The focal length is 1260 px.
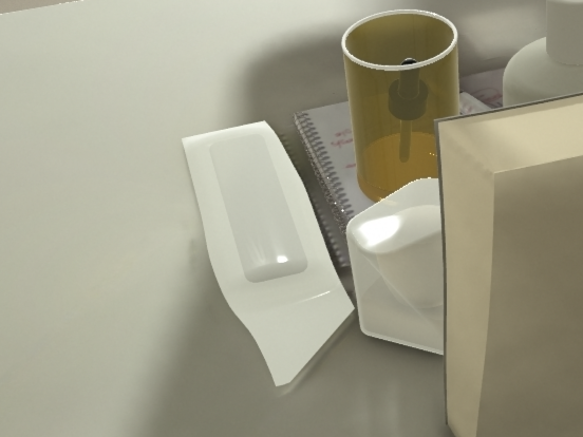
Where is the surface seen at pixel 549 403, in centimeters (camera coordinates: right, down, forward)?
(11.1, 8.0, 54.8)

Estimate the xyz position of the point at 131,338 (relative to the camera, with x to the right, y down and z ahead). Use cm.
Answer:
(-9.1, 6.8, 71.7)

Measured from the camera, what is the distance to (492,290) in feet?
1.47

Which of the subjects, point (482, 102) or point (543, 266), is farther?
point (482, 102)

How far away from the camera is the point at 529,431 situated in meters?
0.57

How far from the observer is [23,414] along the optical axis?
679 mm

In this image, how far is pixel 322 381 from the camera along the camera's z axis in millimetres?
673

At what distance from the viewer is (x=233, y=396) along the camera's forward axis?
671mm

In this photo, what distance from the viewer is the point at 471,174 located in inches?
15.98

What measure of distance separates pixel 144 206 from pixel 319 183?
0.375 ft

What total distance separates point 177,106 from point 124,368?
0.879ft

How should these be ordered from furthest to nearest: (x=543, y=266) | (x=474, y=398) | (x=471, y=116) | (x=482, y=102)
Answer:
1. (x=482, y=102)
2. (x=474, y=398)
3. (x=543, y=266)
4. (x=471, y=116)

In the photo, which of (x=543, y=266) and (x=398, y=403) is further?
(x=398, y=403)

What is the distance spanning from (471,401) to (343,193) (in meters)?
0.26

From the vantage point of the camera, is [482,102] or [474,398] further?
[482,102]

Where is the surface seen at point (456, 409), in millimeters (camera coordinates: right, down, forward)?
(76, 88, 585)

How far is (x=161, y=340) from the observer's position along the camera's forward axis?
71.3 cm

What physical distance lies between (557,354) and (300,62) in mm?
476

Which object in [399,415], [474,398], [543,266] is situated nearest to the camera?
[543,266]

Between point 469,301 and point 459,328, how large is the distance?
3.2 cm

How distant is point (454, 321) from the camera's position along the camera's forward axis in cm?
50.9

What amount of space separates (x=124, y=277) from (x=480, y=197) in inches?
15.28

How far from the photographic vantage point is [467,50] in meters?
0.93
